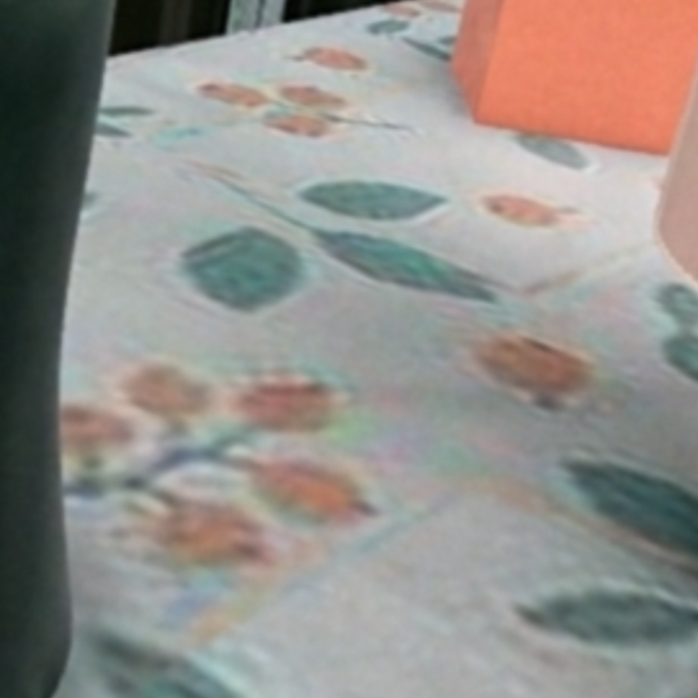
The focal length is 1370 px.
1. Give me the range from the camera to the point at (63, 266).
A: 10 cm
B: 15 cm
C: 6 cm
B
2. What's the z-distance of the point at (39, 318) from the camera?
A: 15 cm
B: 11 cm
A
3. How far into the scene is the point at (96, 372), counting from the camera?
A: 26 cm
B: 15 cm
A
4. Measured from the camera, is the point at (132, 415) farther than the point at (410, 150)?
A: No
B: Yes
A
5. Find the distance between the point at (681, 99) and the camera.
A: 67 cm
B: 45 cm
B
6. Please report the distance between the lens and the point at (256, 148).
A: 39 cm
B: 70 cm
A
7. Estimate how far the point at (63, 266) lies from the point at (132, 415) in the physical scene.
A: 6 cm
B: 4 cm
C: 2 cm
D: 10 cm
D
